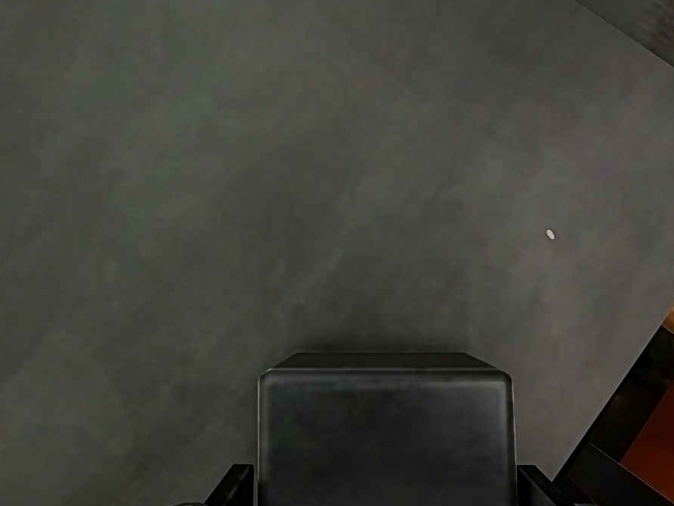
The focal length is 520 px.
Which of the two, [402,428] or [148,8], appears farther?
[148,8]

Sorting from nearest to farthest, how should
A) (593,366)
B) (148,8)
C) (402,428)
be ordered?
(402,428)
(593,366)
(148,8)

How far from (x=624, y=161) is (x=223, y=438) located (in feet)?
0.698

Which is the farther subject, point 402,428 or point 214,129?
point 214,129

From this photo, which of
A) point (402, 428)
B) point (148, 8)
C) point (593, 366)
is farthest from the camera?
point (148, 8)

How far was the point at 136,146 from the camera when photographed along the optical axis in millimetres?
238

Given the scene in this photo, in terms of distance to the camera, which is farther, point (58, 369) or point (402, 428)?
point (58, 369)

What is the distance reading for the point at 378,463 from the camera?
0.501 feet

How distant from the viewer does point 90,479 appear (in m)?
0.231

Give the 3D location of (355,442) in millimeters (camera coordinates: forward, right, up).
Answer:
(154, 6, -55)

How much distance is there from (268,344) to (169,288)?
50mm

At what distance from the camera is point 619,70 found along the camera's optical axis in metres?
0.226

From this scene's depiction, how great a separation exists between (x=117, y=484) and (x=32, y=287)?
9.3 centimetres

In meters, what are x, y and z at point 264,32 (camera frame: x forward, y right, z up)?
(0.238, -0.033, 0.102)

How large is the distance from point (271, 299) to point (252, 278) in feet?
0.041

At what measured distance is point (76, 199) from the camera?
239mm

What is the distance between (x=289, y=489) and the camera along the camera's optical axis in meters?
0.154

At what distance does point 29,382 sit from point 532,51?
26.7cm

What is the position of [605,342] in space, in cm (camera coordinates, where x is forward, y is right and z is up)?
(22.0, 11.6, -3.8)

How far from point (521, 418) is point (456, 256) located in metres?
0.074

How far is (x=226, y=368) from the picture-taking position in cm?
23.0

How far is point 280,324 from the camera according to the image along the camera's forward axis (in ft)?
0.752

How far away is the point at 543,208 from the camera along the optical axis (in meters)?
0.225
